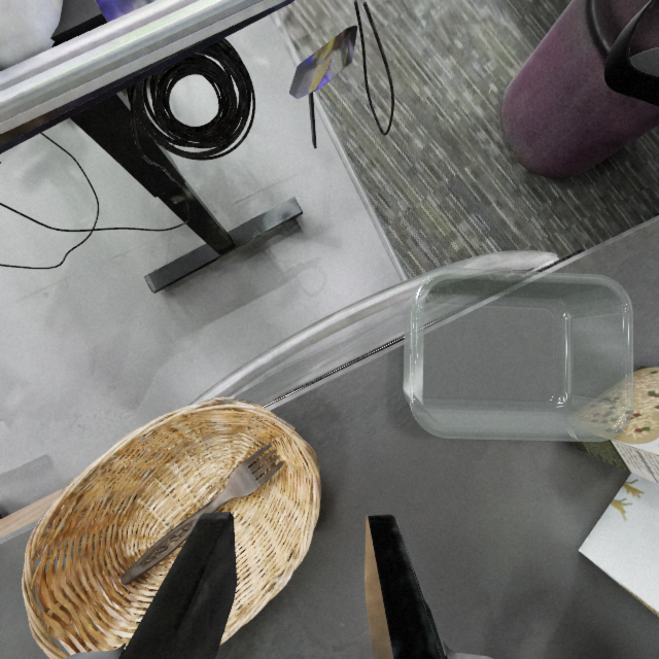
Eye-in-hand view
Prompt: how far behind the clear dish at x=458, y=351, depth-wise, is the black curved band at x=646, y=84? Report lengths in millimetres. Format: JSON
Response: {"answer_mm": 404}

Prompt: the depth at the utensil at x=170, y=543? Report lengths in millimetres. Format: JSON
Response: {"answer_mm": 261}

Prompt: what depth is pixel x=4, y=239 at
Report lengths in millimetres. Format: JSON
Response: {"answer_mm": 1117}

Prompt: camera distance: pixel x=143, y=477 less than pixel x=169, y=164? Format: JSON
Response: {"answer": true}

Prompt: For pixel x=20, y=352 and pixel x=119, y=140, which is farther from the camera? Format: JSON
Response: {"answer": "pixel x=20, y=352"}

